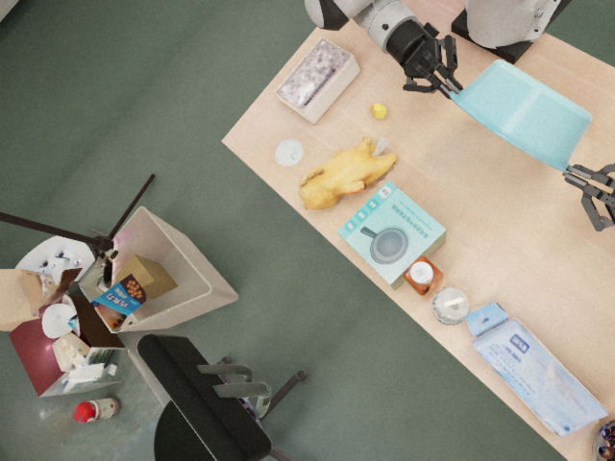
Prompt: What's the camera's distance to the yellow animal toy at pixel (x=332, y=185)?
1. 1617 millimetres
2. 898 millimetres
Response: 2

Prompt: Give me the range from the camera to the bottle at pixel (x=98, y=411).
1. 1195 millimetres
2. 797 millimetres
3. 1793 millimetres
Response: 3

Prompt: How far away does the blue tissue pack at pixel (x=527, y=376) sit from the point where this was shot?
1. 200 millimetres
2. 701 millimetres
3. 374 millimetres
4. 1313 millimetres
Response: 2

